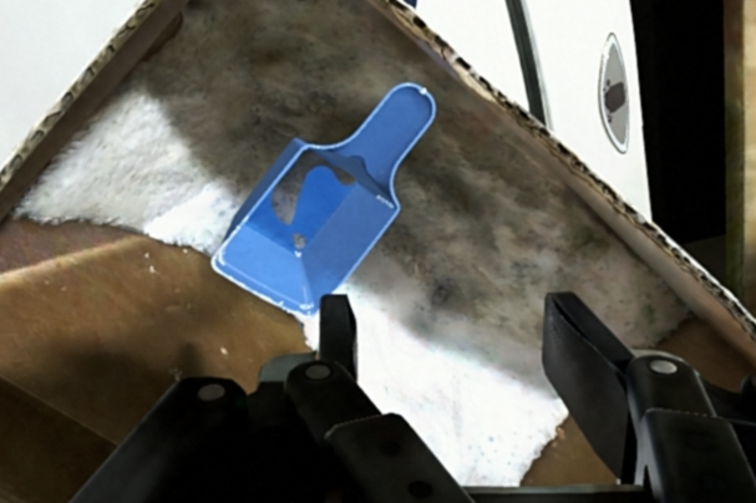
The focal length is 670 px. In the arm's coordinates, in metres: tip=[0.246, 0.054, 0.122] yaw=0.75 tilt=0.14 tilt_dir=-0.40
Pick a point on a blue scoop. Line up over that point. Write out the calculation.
Blue scoop: at (361, 207)
Where the gripper would land: (365, 143)
Gap right in the picture ≈ 0.001 m
Gap up in the picture ≈ -0.041 m
Picture right, in the arm's axes = (cos(yaw), sin(yaw)) = (cos(0.75), sin(0.75)) = (0.732, 0.682)
Picture up, in the arm's axes = (-sin(yaw), cos(yaw)) = (-0.682, 0.732)
Move = gap right × picture right + gap up × picture up = 0.001 × (0.732, 0.682) + (-0.041) × (-0.682, 0.732) = (0.029, -0.029) m
New position = tip + move = (0.246, 0.054) + (0.029, -0.029) = (0.275, 0.025) m
Distance to move = √(0.029² + (-0.029)²) = 0.041 m
Lined up to begin with (within 0.02 m)? 0.041 ≥ 0.02, so no
